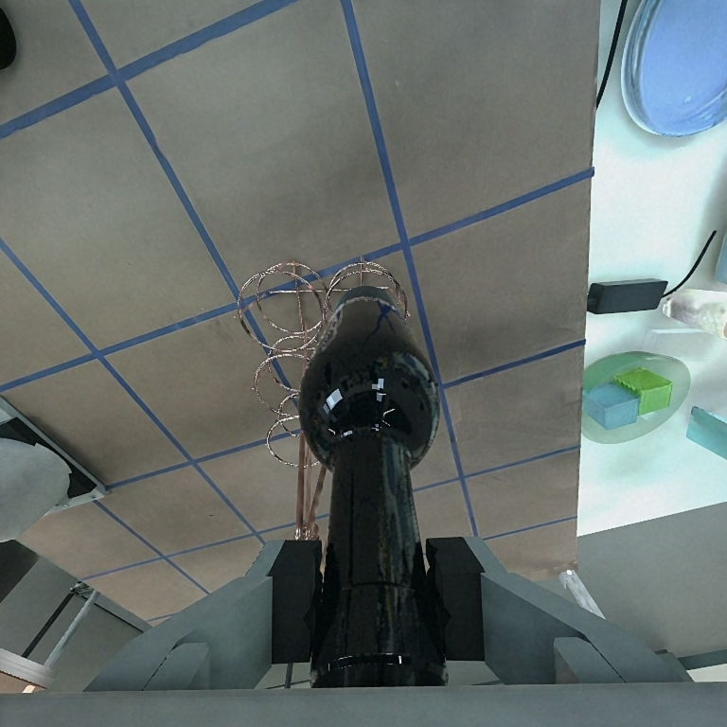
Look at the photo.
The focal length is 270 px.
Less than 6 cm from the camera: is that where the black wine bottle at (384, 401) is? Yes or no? no
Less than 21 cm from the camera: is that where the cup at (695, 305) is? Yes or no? no
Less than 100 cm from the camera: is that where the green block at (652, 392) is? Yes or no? yes
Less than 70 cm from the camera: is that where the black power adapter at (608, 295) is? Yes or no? yes
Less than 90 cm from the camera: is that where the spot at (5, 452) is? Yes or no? yes
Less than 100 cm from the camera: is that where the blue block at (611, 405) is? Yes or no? yes
